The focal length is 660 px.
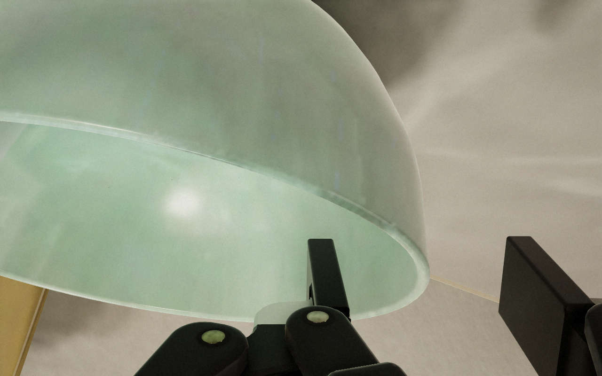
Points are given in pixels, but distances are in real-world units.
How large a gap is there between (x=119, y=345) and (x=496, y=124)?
35.1 centimetres

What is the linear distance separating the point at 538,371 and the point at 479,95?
0.102 m

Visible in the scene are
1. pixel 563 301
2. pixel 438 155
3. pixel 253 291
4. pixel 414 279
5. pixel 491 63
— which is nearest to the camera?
pixel 563 301

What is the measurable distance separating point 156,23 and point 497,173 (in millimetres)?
184

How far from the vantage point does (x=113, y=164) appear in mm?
237

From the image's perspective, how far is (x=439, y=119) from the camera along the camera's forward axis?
0.770 feet

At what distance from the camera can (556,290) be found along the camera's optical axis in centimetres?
13.6

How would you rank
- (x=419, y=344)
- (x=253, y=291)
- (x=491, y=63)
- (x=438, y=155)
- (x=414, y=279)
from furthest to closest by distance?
(x=419, y=344)
(x=438, y=155)
(x=253, y=291)
(x=491, y=63)
(x=414, y=279)

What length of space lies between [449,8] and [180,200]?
0.119 metres

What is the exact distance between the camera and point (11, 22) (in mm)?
117

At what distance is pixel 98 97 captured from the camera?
108 millimetres

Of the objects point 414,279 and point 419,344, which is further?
point 419,344

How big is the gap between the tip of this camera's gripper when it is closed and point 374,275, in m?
0.032

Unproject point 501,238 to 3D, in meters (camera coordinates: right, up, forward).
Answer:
(0.101, -0.026, 0.334)

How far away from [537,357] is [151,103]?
9.8 cm

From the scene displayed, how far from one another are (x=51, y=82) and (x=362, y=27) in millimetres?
107

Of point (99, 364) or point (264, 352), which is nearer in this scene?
point (264, 352)

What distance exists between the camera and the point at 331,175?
0.119 m

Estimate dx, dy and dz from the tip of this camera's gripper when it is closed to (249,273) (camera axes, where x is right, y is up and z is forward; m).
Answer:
(-0.048, -0.010, 0.068)

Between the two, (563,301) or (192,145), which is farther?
(563,301)

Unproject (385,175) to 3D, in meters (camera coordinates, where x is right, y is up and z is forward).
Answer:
(0.017, 0.003, 0.133)

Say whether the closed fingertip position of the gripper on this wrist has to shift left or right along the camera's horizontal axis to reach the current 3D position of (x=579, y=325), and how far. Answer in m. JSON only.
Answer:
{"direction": "right", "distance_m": 0.025}

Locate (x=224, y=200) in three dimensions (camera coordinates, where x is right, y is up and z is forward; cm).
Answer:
(-2.8, -0.5, 24.2)

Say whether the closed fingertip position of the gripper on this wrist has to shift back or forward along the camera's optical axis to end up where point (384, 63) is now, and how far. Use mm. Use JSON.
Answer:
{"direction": "forward", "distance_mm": 39}

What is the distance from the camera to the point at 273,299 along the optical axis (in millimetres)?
230

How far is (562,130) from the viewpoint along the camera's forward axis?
9.06 inches

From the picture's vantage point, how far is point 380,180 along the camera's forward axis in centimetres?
13.1
